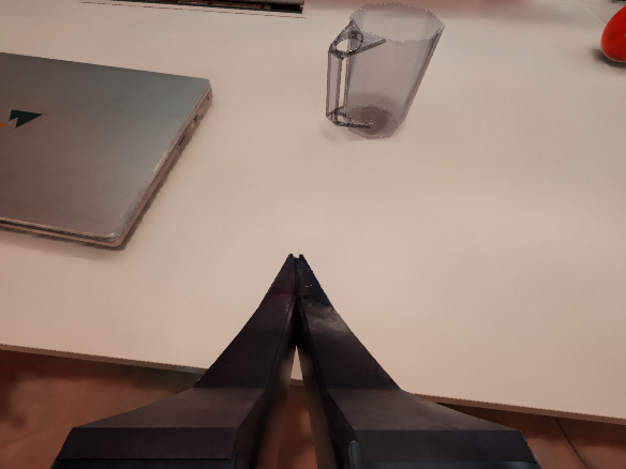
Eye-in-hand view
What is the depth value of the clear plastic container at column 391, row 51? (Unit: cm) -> around 25.8 centimeters
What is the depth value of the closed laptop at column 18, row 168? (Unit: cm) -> around 25.7 centimeters
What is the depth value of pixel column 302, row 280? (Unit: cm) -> around 9.9 centimeters
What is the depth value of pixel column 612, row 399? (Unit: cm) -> around 20.8 centimeters
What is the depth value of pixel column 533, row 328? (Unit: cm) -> around 23.2 centimeters
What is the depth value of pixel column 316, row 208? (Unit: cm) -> around 28.2 centimeters
